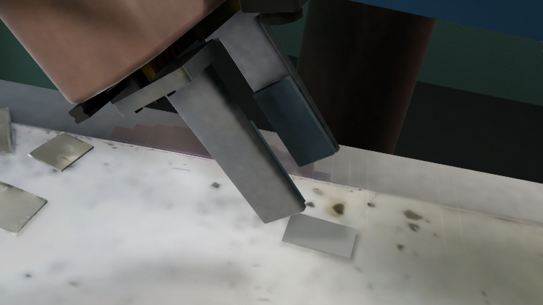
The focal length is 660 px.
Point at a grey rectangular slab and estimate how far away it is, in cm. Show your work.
Position in the image: (328, 235)
Endpoints: (286, 226), (353, 244)
Apparent size = sqrt((353 - 286)^2 + (244 - 226)^2) = 69 px
Physical size ≈ 3.3 cm
Depth = focal length * physical size / apparent size = 660 * 3.3 / 69 = 31.6 cm
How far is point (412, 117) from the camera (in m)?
1.835
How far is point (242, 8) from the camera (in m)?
0.249
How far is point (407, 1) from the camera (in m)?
0.156
